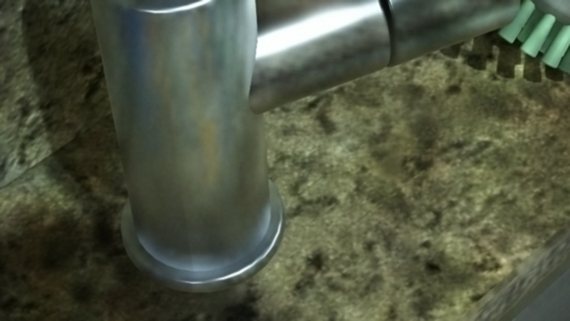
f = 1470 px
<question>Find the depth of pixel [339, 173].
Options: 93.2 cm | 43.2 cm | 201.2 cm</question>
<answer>43.2 cm</answer>
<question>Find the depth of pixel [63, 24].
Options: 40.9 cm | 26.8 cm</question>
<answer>40.9 cm</answer>
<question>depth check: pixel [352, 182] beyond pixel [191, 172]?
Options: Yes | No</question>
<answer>Yes</answer>
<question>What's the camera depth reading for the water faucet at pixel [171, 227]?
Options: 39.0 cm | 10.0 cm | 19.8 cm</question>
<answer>39.0 cm</answer>
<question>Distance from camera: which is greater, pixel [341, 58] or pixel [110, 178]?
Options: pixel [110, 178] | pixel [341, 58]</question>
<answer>pixel [110, 178]</answer>
